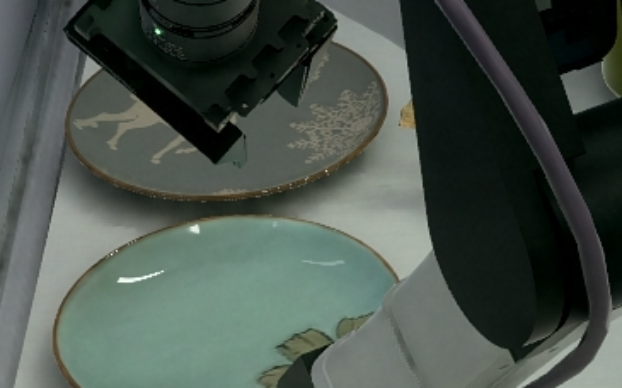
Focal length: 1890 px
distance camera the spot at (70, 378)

104.0 centimeters, roughly.

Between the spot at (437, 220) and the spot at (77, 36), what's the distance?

Looks like 37.7 centimeters.

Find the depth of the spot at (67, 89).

I'd estimate 139.4 centimeters.

